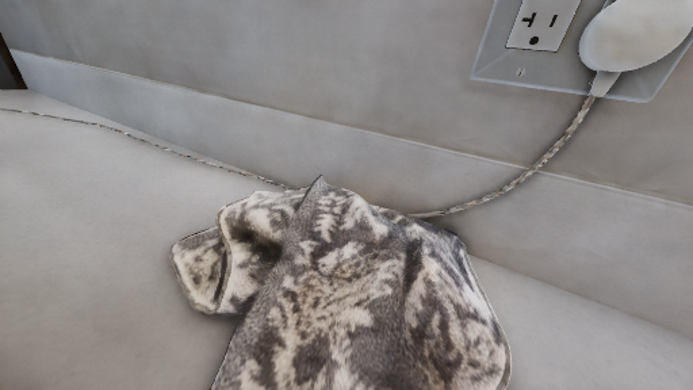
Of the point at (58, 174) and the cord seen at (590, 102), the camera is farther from the point at (58, 174).
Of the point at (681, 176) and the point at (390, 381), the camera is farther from the point at (681, 176).
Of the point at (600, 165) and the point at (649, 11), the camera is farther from the point at (600, 165).
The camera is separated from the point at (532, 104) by nineteen centimetres.
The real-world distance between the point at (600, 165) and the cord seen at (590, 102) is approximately six centimetres.
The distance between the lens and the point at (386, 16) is twenty-one centimetres.
